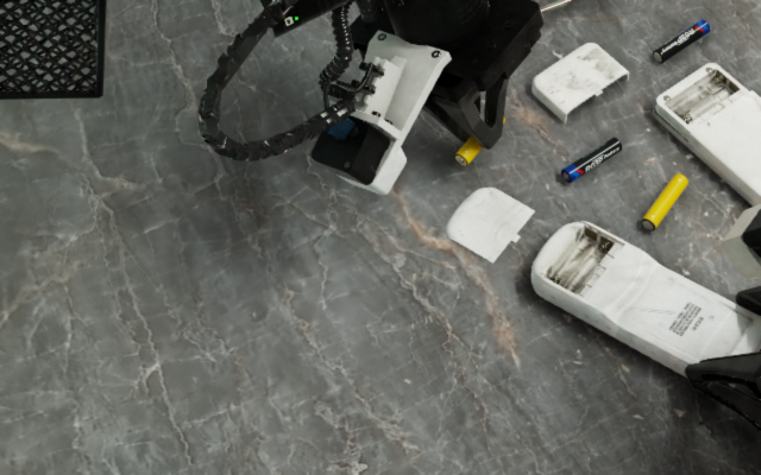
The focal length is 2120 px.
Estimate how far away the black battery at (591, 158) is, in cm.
139.2
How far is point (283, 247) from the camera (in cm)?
129.1
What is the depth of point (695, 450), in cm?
120.8
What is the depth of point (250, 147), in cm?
113.2
